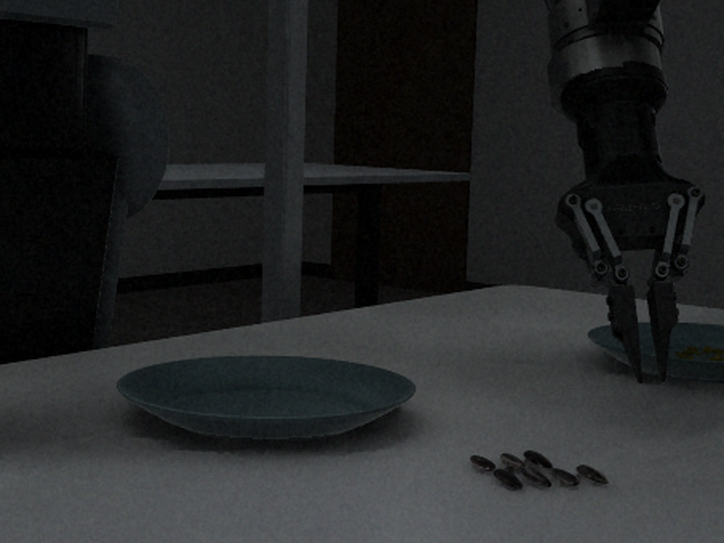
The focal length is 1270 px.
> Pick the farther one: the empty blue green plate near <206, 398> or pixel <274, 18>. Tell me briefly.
Pixel <274, 18> is the farther one.
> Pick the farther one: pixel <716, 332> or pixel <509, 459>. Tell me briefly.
Pixel <716, 332> is the farther one.
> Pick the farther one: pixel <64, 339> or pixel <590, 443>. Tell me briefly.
Pixel <64, 339> is the farther one.
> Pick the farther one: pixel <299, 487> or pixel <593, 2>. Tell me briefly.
Pixel <593, 2> is the farther one.
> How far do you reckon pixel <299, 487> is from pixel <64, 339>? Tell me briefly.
Roughly 44.6 cm in a straight line.
